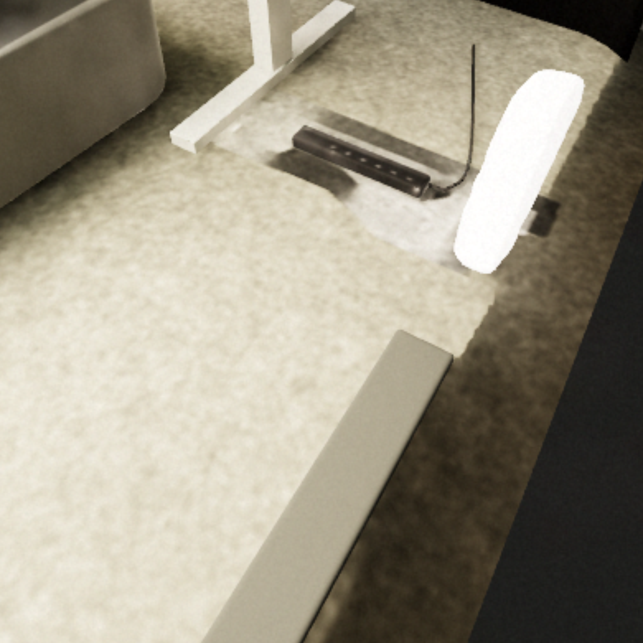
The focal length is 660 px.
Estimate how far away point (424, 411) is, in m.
0.981
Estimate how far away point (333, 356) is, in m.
1.050
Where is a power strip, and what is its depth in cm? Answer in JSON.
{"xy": [417, 182], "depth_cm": 128.4}
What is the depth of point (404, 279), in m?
1.164
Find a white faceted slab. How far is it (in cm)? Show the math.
Pixel: (498, 208)
Endpoints: (468, 266), (559, 71)
Apparent size = sqrt((559 - 468)**2 + (266 - 71)**2) = 215 px
Actual size ~ 33.6 cm
Depth = focal length * actual size / apparent size = 660 * 33.6 / 215 = 103.1 cm
